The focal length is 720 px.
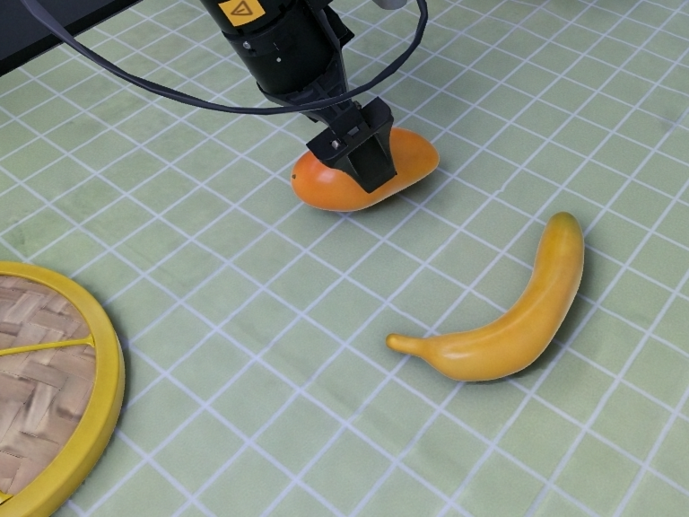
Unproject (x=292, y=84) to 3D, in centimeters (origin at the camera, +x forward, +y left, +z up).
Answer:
(46.0, 3.3, 11.0)

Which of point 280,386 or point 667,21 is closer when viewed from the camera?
point 280,386

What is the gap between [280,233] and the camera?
56.4cm

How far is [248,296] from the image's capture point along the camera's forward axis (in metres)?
0.523

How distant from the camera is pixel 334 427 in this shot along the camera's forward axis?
45.5 cm

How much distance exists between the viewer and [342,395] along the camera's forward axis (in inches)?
18.52

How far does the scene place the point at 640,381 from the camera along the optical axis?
47.9cm

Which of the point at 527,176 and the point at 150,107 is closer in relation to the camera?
the point at 527,176

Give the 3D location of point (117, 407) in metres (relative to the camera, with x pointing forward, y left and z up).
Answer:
(0.454, 0.143, -0.093)

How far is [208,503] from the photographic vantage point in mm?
422

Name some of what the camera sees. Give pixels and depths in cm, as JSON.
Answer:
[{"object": "yellow banana", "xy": [511, 355], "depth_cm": 45.6}]

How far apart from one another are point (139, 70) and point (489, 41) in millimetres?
354

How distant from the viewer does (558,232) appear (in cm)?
52.5

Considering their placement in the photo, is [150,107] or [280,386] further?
[150,107]

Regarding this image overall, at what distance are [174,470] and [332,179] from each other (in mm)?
231

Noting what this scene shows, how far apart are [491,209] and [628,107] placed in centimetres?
20.0

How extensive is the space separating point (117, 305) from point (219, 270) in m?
0.076

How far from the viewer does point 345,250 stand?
55.4 centimetres
